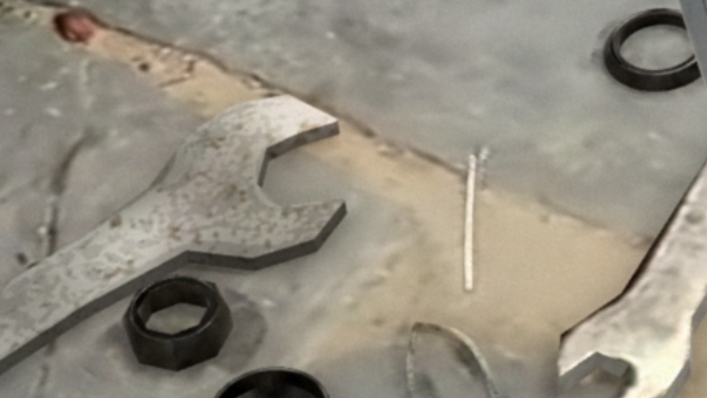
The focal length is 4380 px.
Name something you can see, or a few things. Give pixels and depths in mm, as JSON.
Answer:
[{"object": "long silver wrench", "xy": [667, 314], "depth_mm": 1357}, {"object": "large grey wrench", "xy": [103, 262], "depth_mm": 1410}]

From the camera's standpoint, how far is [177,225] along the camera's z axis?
141.8cm

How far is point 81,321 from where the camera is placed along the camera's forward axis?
1.40 metres

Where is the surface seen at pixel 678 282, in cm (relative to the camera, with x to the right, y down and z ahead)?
(10.2, 2.6, 136.6)

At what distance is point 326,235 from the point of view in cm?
141.1

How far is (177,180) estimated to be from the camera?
1.43 meters

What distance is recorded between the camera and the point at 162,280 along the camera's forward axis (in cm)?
139.4

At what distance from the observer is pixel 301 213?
1.41m

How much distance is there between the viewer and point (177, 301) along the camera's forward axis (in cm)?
140.0

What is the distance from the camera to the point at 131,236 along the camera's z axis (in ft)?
4.65

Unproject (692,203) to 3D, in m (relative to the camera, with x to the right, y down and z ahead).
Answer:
(0.108, 0.002, 1.390)
